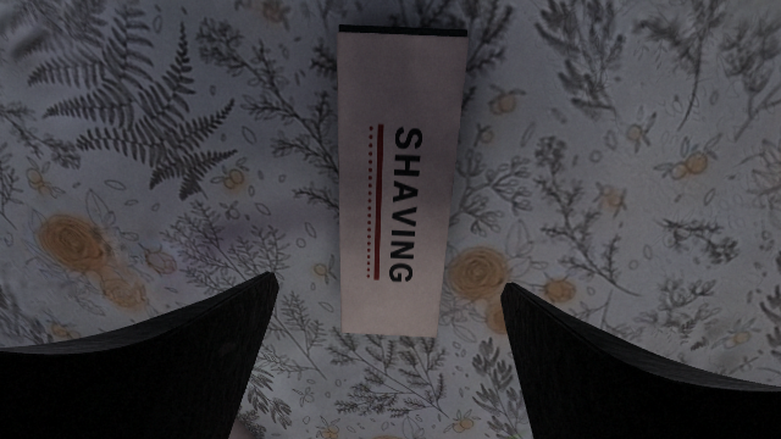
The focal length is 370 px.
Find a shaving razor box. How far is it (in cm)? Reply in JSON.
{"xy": [406, 77], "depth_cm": 16.4}
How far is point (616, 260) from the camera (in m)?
0.233
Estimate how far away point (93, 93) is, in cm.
20.4
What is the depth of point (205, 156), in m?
0.215
